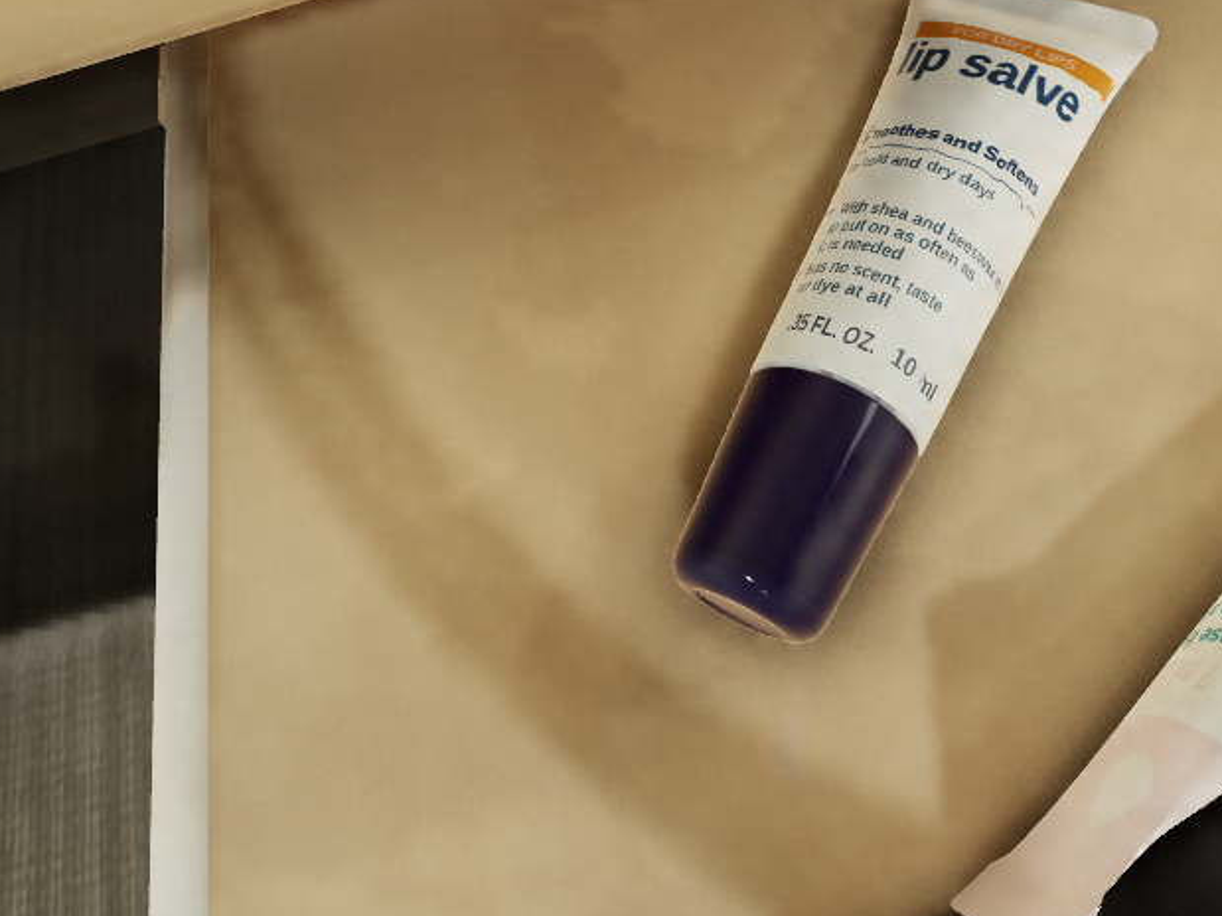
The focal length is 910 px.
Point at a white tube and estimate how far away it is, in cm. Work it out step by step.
Pixel: (958, 70)
Edges: (854, 149), (1034, 238)
Size in pixels = √((1034 - 854)² + (238 - 149)²) = 201 px
Real size ≈ 2.1 cm
Distance = focal length · real size / size in pixels = 910 · 2.1 / 201 = 9.5 cm
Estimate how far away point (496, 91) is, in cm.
12.3
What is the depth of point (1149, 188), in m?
0.107
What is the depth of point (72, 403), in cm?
93.3
